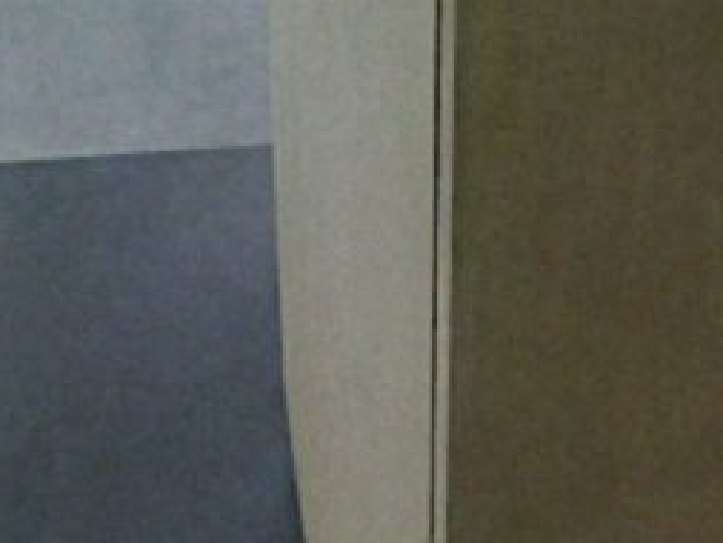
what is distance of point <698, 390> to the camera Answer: 432 mm.
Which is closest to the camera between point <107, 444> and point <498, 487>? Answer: Point <498, 487>.
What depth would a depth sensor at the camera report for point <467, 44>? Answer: 371 mm.
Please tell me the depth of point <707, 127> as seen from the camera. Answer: 389 mm.
